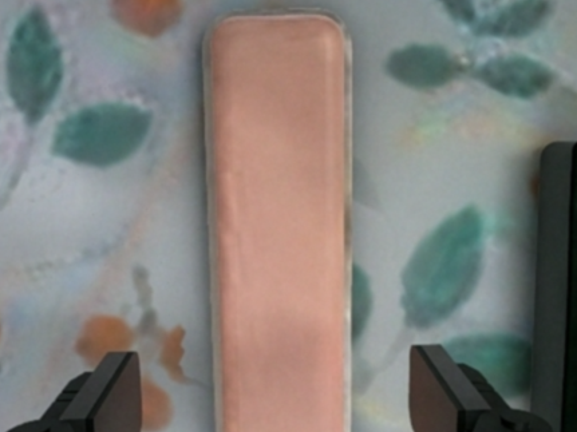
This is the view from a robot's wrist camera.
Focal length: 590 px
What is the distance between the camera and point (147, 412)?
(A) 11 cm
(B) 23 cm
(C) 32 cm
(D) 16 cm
(B)
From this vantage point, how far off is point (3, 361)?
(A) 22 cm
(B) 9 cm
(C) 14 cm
(A)
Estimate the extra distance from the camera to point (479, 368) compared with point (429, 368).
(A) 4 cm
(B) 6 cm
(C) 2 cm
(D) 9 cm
(D)
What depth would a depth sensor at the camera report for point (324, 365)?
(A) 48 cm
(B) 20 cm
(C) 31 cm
(B)
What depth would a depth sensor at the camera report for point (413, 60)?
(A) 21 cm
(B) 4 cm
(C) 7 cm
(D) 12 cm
(A)
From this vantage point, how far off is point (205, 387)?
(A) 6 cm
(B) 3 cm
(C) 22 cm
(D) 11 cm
(C)
